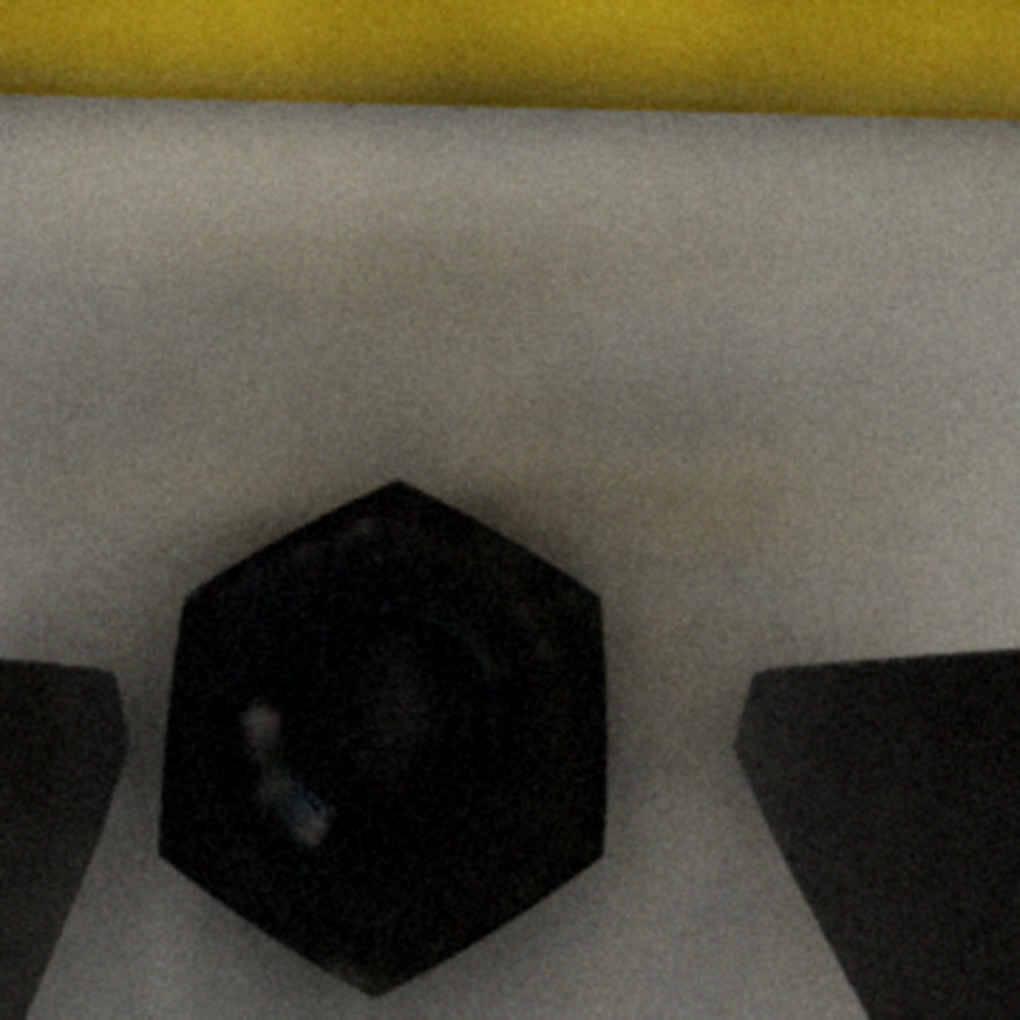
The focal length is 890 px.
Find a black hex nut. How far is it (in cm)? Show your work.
Position in the image: (389, 568)
Edge pixels: (171, 863), (600, 606)
Apparent span = √((600 − 171)² + (863 − 606)²) = 500 px
Physical span ≈ 5.1 cm
Depth = focal length × physical span ÷ apparent span = 890 × 5.1 ÷ 500 = 9.1 cm
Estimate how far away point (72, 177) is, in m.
0.127
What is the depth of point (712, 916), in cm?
10.7
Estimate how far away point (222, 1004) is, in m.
0.105
